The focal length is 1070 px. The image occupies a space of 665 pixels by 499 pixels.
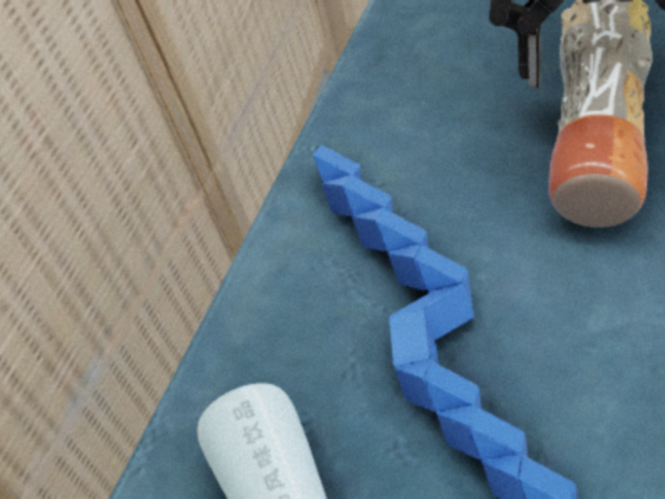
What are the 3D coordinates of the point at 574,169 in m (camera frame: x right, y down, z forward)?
(0.149, -0.049, 0.658)

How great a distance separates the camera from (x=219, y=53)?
1402 millimetres

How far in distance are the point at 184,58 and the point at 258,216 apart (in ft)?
1.975

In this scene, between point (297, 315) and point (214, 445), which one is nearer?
point (214, 445)

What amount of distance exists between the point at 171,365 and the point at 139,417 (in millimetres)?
84

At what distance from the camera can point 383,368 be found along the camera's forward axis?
66.5cm

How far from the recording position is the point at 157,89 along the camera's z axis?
125.2 centimetres

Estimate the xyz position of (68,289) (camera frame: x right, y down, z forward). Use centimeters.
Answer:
(-29.6, 4.4, 119.7)

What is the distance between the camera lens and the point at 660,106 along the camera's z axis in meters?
0.749

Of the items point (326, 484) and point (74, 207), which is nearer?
point (326, 484)

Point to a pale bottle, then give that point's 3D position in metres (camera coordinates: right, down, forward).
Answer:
(266, 445), at (-0.036, 0.108, 0.586)

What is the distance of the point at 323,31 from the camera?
181.2 cm

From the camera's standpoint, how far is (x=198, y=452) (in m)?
0.653

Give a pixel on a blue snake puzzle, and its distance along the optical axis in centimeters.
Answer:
[435,381], 61.7 centimeters

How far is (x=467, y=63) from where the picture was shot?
80.6 cm

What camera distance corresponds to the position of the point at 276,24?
5.230ft

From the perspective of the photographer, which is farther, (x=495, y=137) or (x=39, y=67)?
(x=39, y=67)

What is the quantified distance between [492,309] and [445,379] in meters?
0.073

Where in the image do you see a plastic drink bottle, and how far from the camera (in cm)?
(600, 118), 67.5 cm

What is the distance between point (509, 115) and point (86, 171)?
0.567 metres
